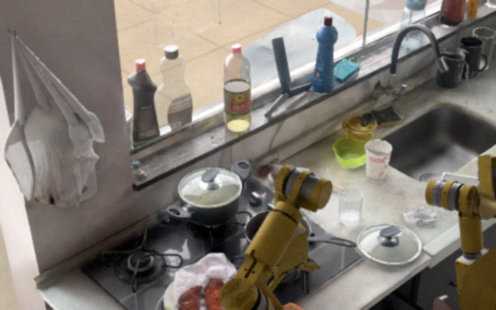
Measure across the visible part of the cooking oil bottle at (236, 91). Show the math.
Real span ≈ 7.6 cm
Endpoints: (223, 92), (250, 91)
Span in the image = √((250 - 223)² + (92 - 91)²) = 27 px
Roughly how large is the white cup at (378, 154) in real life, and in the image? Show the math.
Real span ≈ 12.4 cm
Endpoints: (378, 139), (378, 181)
Span in the image = 181 - 139 = 42 px
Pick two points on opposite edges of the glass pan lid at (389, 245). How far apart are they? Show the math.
Real span ≈ 17.0 cm
Endpoints: (357, 245), (421, 245)
Span in the image = 421 - 357 = 64 px
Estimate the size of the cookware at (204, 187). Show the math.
Real span ≈ 17.0 cm
Endpoints: (178, 187), (241, 187)
Span in the image = 241 - 178 = 63 px
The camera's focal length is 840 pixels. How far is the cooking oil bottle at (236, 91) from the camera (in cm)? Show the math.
Distance = focal length · real span / span in the image = 840 · 7.6 / 27 = 236.4 cm
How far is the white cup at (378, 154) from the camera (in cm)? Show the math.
Distance = focal length · real span / span in the image = 840 · 12.4 / 42 = 248.0 cm
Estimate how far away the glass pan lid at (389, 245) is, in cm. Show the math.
Distance = focal length · real span / span in the image = 840 · 17.0 / 64 = 223.1 cm
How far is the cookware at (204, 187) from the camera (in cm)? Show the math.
Distance = focal length · real span / span in the image = 840 · 17.0 / 63 = 226.7 cm
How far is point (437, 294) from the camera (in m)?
2.42
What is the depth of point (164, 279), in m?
2.15
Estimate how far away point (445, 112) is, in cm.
291.5
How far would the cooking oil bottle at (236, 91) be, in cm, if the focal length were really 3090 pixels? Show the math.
Distance = focal length · real span / span in the image = 3090 · 7.6 / 27 = 869.8 cm
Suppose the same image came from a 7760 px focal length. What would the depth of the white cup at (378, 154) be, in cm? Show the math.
Distance = focal length · real span / span in the image = 7760 · 12.4 / 42 = 2291.0 cm
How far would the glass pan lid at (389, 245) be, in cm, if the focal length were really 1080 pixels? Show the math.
Distance = focal length · real span / span in the image = 1080 · 17.0 / 64 = 286.9 cm
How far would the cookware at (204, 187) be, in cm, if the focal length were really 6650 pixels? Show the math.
Distance = focal length · real span / span in the image = 6650 · 17.0 / 63 = 1794.4 cm
